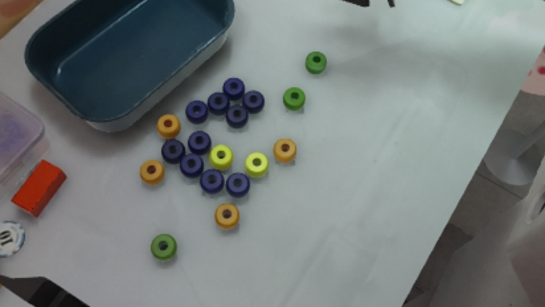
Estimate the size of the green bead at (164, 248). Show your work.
Physical size ≈ 2.8 cm
Endpoints: (164, 234), (164, 261)
Size in the image = 261 - 234 = 27 px
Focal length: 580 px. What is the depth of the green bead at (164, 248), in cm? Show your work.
Depth = focal length × physical size / size in the image = 580 × 2.8 / 27 = 60.1 cm
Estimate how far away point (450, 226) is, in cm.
118.8
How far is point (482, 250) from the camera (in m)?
0.699
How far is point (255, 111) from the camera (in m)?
0.713
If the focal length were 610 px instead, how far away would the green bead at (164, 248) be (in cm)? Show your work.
Depth = focal length × physical size / size in the image = 610 × 2.8 / 27 = 63.3 cm
